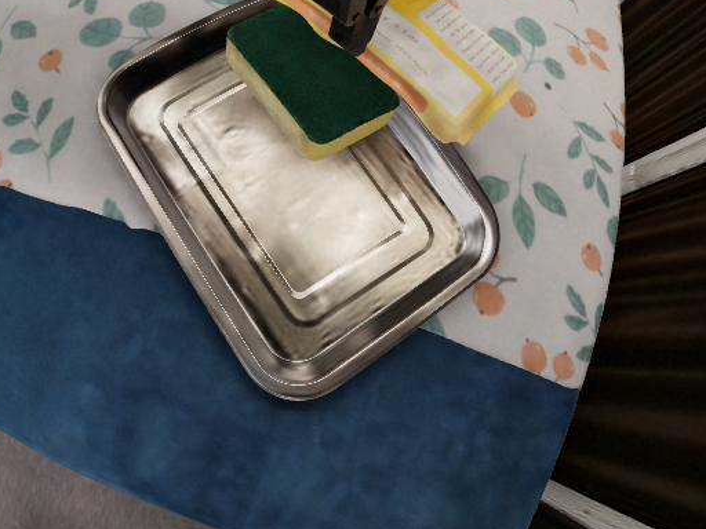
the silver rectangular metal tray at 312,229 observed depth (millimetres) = 276
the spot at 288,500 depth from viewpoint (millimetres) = 247
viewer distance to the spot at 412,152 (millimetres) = 299
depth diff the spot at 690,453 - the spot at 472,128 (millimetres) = 76
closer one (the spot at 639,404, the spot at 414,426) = spot at 414,426
